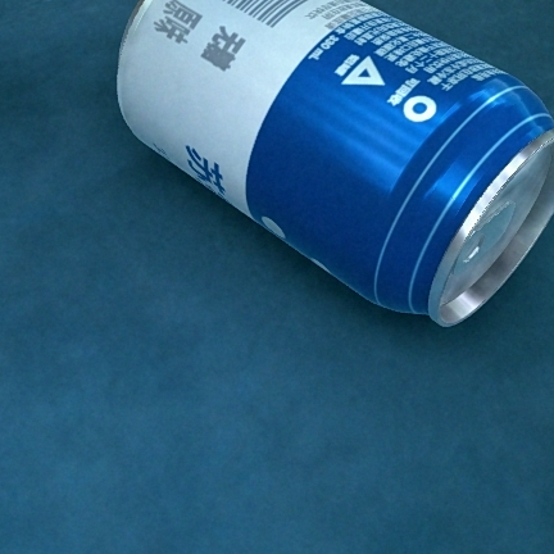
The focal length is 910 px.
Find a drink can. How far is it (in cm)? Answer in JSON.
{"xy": [396, 218], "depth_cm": 20.1}
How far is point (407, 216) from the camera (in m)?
0.200
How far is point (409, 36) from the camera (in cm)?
21.8
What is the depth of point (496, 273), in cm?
23.9
